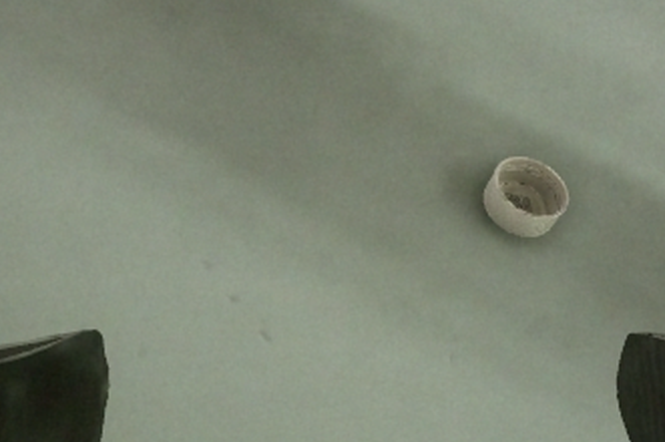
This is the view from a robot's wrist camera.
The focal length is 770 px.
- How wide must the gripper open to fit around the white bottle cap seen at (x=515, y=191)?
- The white bottle cap seen at (x=515, y=191): about 2.9 cm.
